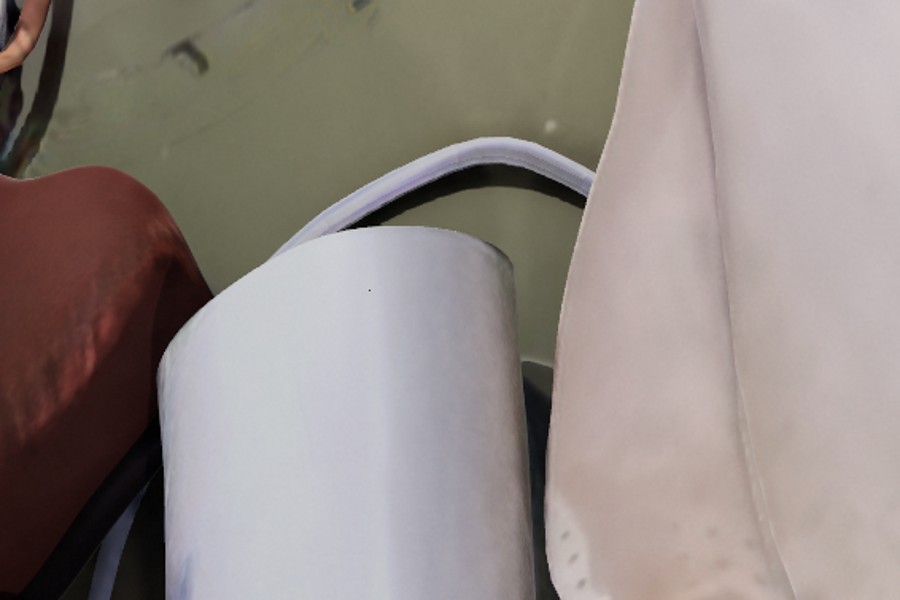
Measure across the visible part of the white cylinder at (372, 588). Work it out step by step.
Real size ≈ 7.5 cm
Endpoints: (165, 596), (533, 582)
Apparent size = √((533 − 165)² + (596 − 582)²) = 368 px
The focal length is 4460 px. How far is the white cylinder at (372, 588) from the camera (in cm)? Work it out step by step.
Depth = focal length × real size ÷ apparent size = 4460 × 7.5 ÷ 368 = 90.9 cm
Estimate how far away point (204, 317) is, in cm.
91.5
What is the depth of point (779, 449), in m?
0.881
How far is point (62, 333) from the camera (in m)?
0.945
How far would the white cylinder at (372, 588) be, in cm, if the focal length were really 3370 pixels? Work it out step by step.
Depth = focal length × real size ÷ apparent size = 3370 × 7.5 ÷ 368 = 68.7 cm
